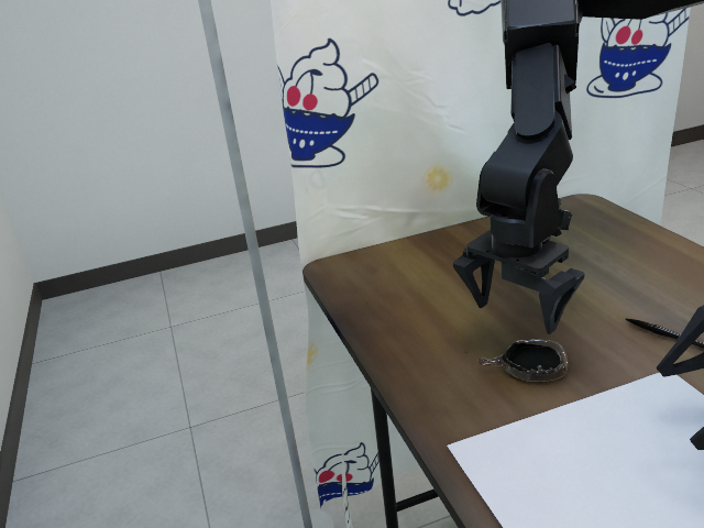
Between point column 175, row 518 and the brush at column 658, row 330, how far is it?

1258 mm

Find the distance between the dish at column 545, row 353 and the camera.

816 mm

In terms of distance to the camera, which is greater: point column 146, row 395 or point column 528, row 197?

point column 146, row 395

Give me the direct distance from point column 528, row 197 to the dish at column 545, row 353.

229 mm

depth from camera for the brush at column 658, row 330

838 mm

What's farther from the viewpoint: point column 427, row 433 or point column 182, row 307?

point column 182, row 307

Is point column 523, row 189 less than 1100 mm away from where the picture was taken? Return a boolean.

true

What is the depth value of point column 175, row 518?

1607 mm

